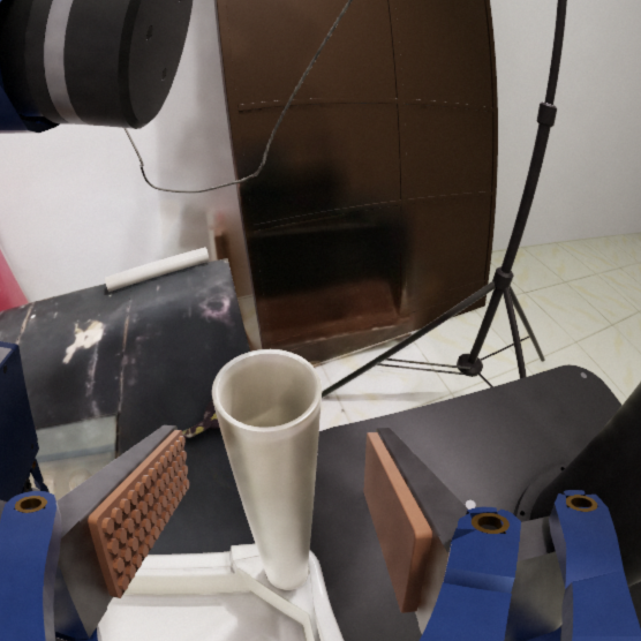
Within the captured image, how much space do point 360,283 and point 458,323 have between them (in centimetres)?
42.0

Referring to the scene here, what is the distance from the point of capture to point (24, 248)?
85.1 centimetres

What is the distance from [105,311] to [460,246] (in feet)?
3.206

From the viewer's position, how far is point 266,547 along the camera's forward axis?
132mm

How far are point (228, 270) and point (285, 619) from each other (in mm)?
528

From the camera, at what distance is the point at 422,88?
32.22 inches

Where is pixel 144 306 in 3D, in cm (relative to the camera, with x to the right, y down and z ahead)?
(-27.6, -2.5, 54.8)

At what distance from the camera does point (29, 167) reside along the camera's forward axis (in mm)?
732

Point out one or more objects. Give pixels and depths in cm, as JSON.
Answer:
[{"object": "white cylindrical tube", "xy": [132, 273], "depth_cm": 57.8}, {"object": "black tripod stand", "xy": [505, 273], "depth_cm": 68.9}, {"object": "off-white hollow tube", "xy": [256, 406], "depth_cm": 10.9}]

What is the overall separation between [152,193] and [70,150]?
26.9 centimetres

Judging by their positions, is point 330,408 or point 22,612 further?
point 330,408

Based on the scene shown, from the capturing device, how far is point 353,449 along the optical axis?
16.33 inches

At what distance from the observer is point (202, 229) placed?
106.7cm

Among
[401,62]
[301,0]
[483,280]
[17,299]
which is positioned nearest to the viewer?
[301,0]

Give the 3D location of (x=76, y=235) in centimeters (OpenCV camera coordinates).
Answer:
(-69.9, -25.5, 90.9)

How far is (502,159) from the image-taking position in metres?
1.289

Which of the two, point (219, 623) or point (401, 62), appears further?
point (401, 62)

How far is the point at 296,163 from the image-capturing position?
2.556ft
